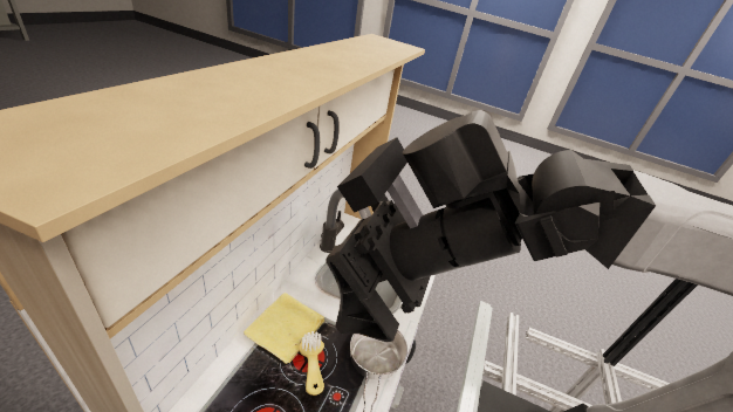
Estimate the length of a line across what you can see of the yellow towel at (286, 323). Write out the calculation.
Actual span ≈ 9.9 cm
Opposite edges: (265, 348), (303, 304)
Span in pixels = √((303 − 265)² + (348 − 304)²) = 58 px
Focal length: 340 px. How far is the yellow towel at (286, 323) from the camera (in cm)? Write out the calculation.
Depth = focal length × actual span / span in pixels = 340 × 9.9 / 58 = 58.0 cm
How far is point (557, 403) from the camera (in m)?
0.632
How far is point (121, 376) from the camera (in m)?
0.265
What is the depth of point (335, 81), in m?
0.385
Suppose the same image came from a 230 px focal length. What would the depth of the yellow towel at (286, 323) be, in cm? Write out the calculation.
Depth = focal length × actual span / span in pixels = 230 × 9.9 / 58 = 39.3 cm
